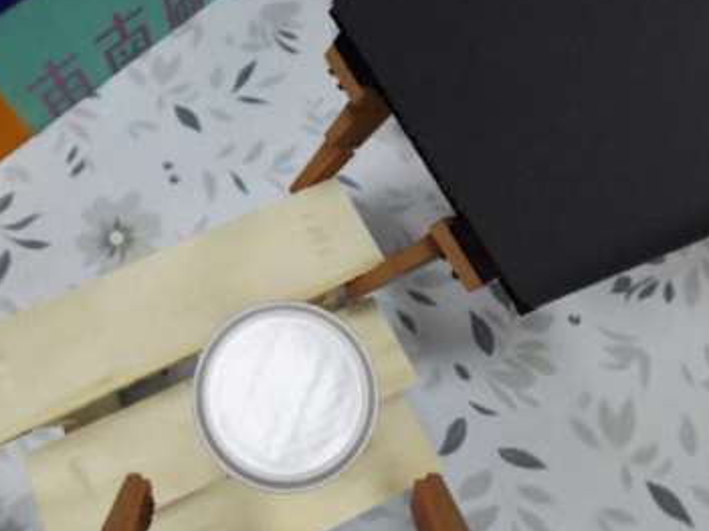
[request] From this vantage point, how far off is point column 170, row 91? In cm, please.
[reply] 35.9 cm
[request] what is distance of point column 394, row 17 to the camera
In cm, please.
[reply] 15.6 cm
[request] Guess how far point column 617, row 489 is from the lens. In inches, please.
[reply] 12.6 in
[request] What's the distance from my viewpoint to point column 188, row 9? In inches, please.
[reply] 15.2 in
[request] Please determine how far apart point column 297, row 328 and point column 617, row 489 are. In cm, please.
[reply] 28.9 cm
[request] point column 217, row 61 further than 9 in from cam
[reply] Yes
